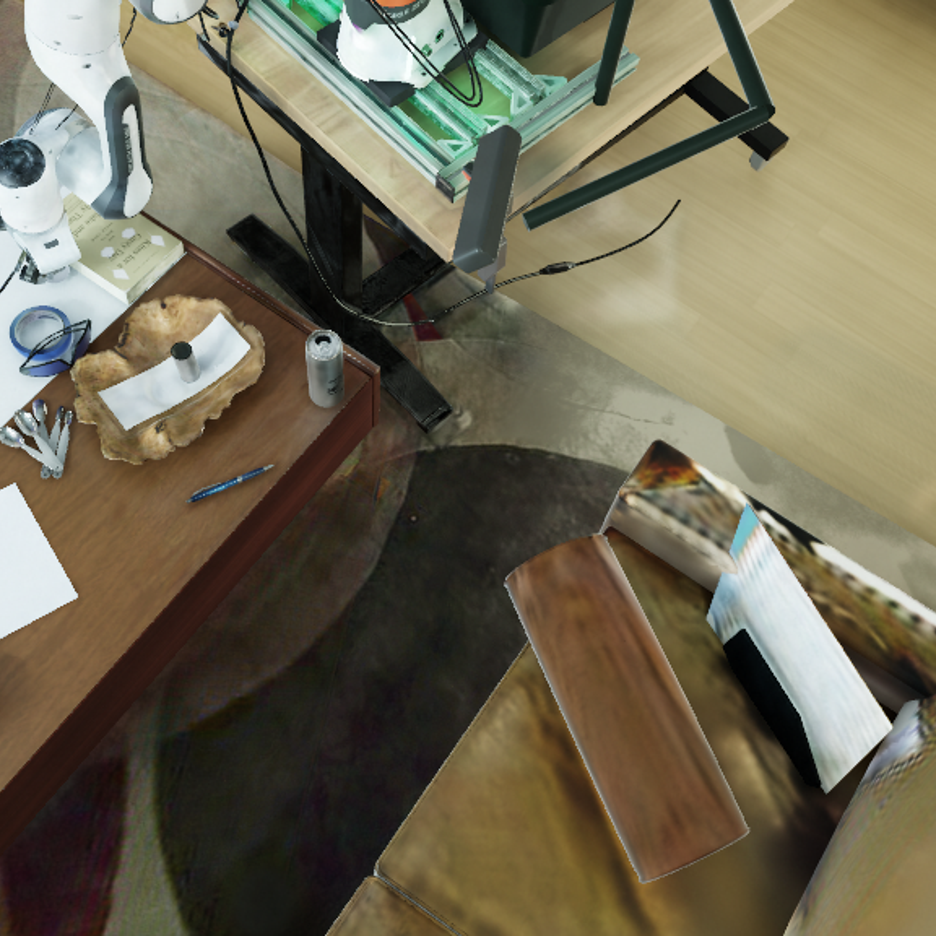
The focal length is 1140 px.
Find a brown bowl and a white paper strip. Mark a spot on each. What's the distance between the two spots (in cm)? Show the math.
Brown bowl: at (155, 441), depth ≈ 176.3 cm
White paper strip: at (145, 395), depth ≈ 181.3 cm
Offset in the image plane ≈ 8.0 cm
Depth offset = 181.3 − 176.3 = 5.0 cm
Straight-line distance = √(offset in the image plane² + depth offset²) = √(8.0² + 5.0²) = 9.4 cm
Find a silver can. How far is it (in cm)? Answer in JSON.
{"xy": [327, 346], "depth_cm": 174.0}
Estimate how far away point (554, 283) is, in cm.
253.4
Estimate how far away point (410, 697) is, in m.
2.094
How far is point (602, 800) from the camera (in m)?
1.588
